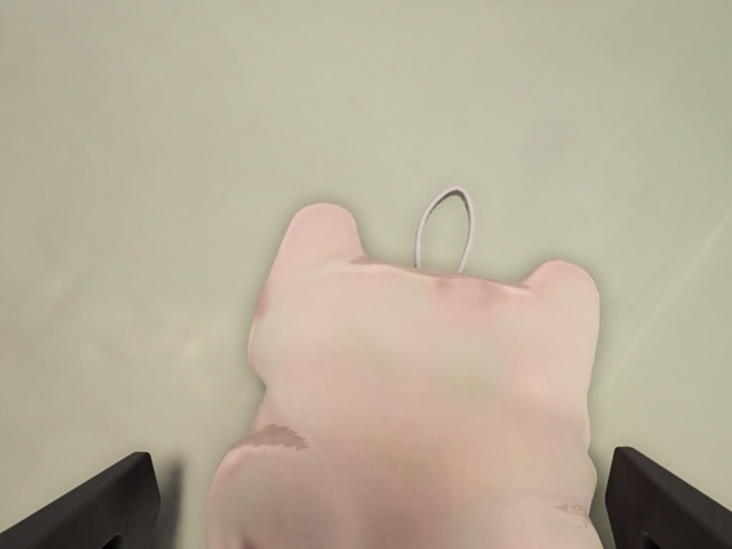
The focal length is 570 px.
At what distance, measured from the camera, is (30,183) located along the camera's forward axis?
0.144m

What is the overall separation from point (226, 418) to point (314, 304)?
4.5 centimetres

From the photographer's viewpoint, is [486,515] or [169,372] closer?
[486,515]

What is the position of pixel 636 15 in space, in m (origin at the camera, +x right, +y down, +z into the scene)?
(0.067, -0.064, 0.142)

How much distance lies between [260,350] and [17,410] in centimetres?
6.9

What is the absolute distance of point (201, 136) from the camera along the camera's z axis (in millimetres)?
143

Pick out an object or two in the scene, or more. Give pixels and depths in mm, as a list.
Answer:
- pink plush keychain [330, 460]: 98 mm

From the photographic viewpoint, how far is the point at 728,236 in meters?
0.133

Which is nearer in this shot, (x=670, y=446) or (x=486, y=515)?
(x=486, y=515)

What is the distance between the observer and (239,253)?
0.139 meters

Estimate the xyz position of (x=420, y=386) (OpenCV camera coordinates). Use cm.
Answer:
(1.0, 2.0, 10.2)

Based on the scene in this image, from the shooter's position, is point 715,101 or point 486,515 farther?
point 715,101

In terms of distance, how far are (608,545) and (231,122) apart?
0.132 m

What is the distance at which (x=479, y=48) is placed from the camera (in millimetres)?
143

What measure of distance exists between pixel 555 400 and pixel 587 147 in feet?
0.216

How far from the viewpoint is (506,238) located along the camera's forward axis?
0.136 metres

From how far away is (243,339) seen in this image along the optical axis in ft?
0.447

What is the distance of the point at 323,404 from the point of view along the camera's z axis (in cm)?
10.3
